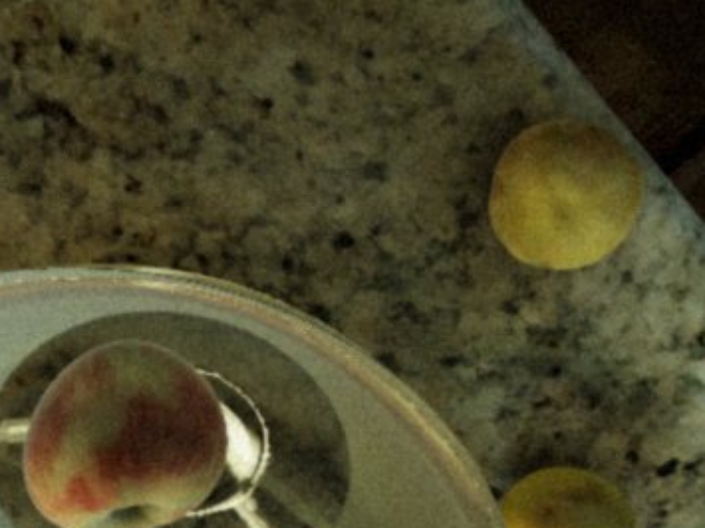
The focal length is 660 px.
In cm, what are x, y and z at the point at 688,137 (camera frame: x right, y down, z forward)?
(62.2, -23.8, 122.9)

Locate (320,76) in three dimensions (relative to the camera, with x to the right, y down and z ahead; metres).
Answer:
(-0.014, -0.080, 0.273)

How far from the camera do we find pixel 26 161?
28.4cm

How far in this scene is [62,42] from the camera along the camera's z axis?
0.864 ft

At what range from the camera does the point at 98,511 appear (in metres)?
0.256

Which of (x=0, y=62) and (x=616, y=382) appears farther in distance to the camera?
(x=616, y=382)

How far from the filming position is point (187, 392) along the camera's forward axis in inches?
10.75

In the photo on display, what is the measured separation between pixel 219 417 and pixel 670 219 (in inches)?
8.71

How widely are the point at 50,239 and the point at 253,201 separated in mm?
96

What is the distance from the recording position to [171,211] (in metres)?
0.296

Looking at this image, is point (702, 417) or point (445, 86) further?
point (702, 417)

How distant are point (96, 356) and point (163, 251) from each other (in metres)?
0.057

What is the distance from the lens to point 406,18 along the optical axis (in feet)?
0.868

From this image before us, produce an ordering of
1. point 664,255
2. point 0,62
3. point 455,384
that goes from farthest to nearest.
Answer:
1. point 455,384
2. point 664,255
3. point 0,62

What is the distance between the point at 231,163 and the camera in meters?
0.288

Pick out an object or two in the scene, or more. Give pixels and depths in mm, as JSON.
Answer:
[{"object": "apple", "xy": [151, 425], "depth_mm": 256}]

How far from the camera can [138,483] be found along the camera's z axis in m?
0.253

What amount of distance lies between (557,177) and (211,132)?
0.145 meters
